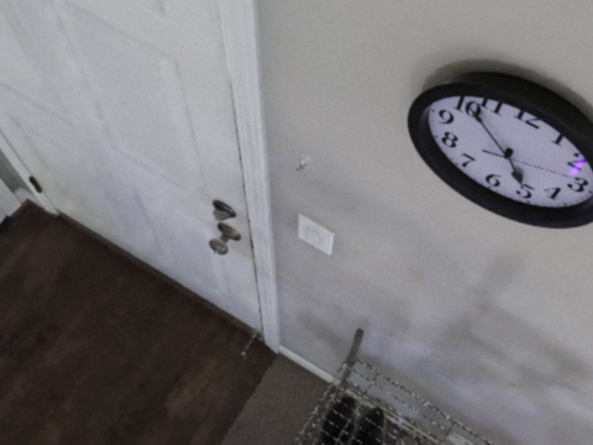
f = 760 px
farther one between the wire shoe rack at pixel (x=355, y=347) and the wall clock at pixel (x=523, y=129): wire shoe rack
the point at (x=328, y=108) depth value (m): 1.08
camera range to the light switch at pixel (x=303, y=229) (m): 1.53
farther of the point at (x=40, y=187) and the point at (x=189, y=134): point at (x=40, y=187)
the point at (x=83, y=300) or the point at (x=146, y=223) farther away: point at (x=83, y=300)
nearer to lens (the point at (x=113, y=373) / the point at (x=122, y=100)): point at (x=122, y=100)
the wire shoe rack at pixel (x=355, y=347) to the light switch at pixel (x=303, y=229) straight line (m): 0.52
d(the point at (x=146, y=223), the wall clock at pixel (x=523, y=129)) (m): 1.63
